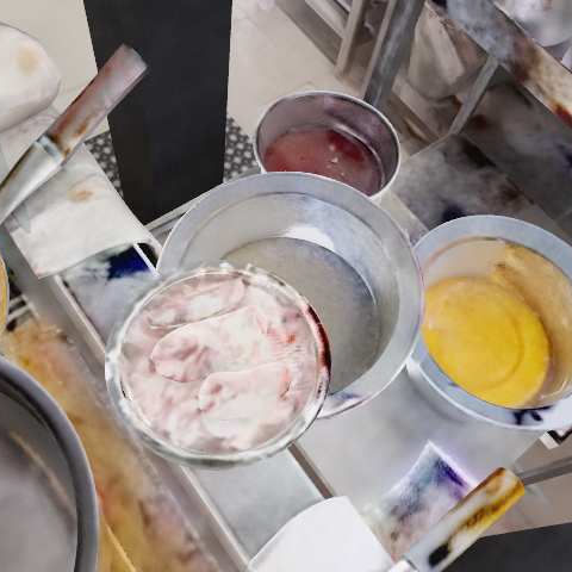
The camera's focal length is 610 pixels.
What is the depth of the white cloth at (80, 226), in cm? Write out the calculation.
Real size ≈ 10.4 cm
Endpoints: (29, 265), (120, 197)
Size in the image = √((120 − 29)² + (265 − 197)²) = 114 px
Distance from the camera = focal length × real size / size in the image = 610 × 10.4 / 114 = 55.6 cm
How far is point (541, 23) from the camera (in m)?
0.679
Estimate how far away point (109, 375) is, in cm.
43.5
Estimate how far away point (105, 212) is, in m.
0.549
